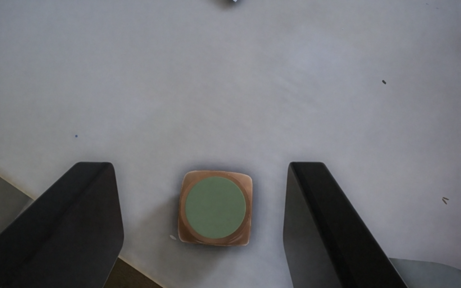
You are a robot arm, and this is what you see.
how far is the hand from the point at (245, 51) at the finger tips 67 millimetres.
20 millimetres forward along the gripper axis — would that still leave it short of the point at (10, 155)? Return a boolean. True
In this picture, the point at (10, 155) is left of the gripper or right? Left.
how much further forward from fingertips to the point at (362, 195) 30 millimetres.
